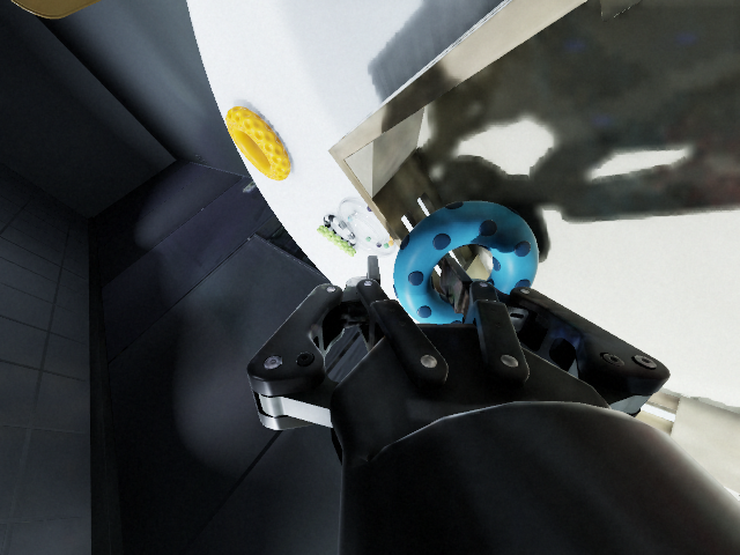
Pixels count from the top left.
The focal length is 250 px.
The range from the camera to the dimpled ring at (250, 131) is 26.3 centimeters.
Depth-wise, of point (679, 504) and point (555, 339), the nearer is point (679, 504).
Point (659, 239) sits 12.1 centimeters from the camera.
Between the dimpled ring at (250, 131) and point (500, 319), the distance is 29.8 centimeters.
